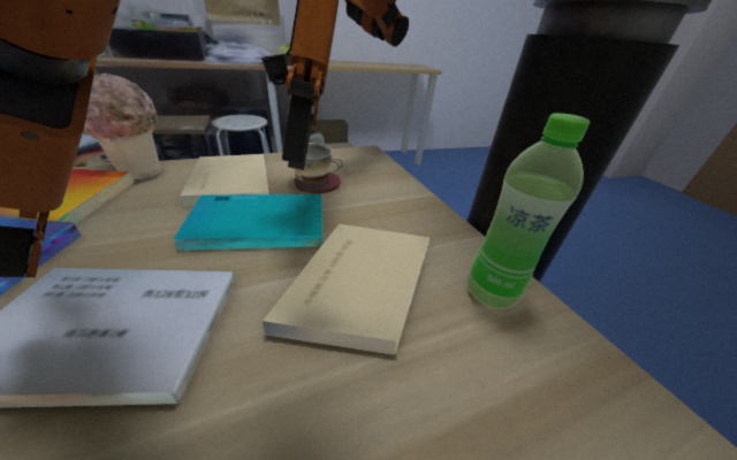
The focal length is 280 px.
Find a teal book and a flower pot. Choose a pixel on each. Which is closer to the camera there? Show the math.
Teal book: at (264, 213), depth: about 43.7 cm
Flower pot: at (133, 143), depth: about 49.7 cm
Compare the depths: 43.7 < 49.7
Answer: teal book
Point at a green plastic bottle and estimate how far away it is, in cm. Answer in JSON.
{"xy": [554, 167], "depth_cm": 24.1}
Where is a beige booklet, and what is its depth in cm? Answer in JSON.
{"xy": [362, 262], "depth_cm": 35.6}
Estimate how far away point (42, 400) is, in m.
0.220
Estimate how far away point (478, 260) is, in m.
0.332
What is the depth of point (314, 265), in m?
0.347
